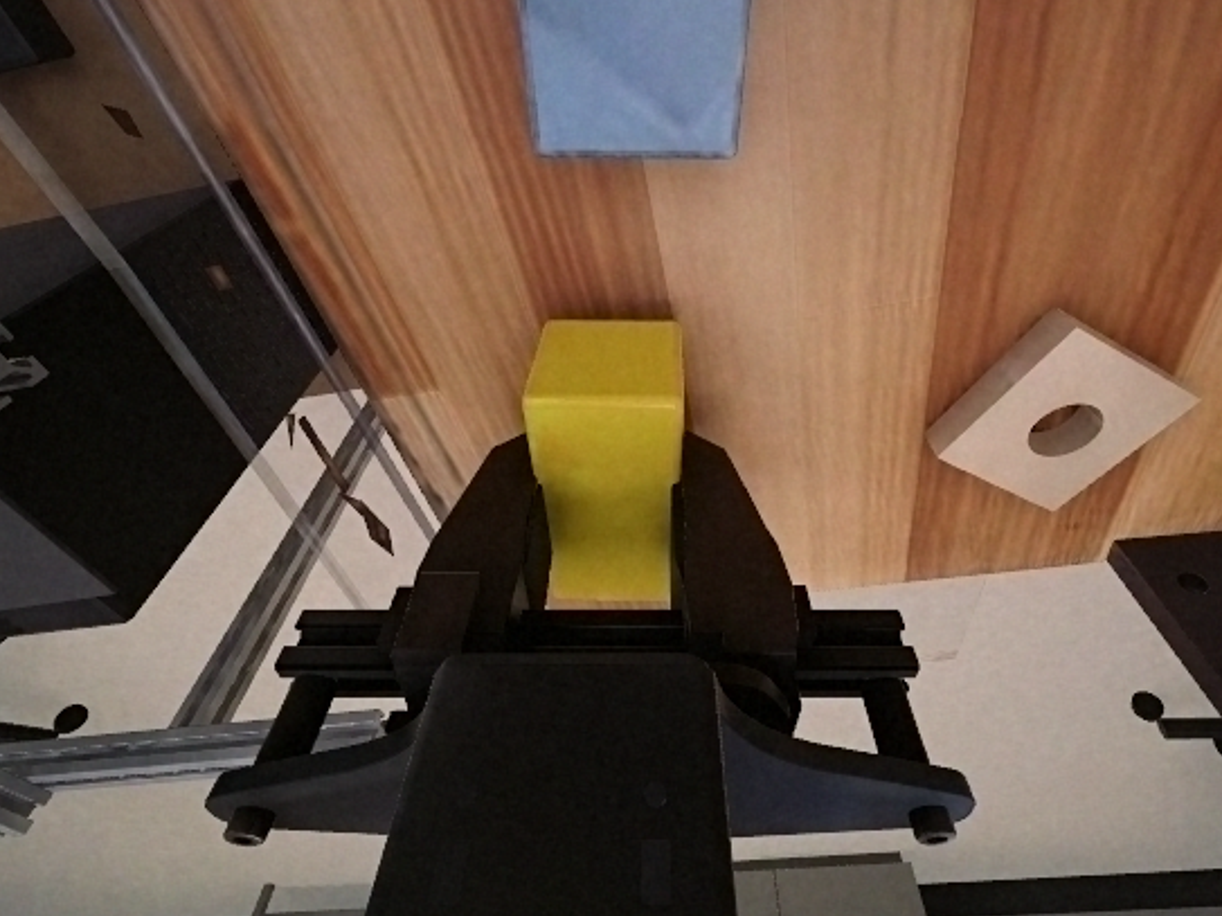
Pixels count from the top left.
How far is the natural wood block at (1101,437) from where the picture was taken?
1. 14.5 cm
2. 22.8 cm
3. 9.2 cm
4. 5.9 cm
1
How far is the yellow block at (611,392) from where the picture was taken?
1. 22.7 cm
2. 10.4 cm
2
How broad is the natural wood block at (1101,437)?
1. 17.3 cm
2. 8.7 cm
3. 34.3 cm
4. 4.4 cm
4
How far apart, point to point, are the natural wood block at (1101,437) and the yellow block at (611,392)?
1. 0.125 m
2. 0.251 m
1
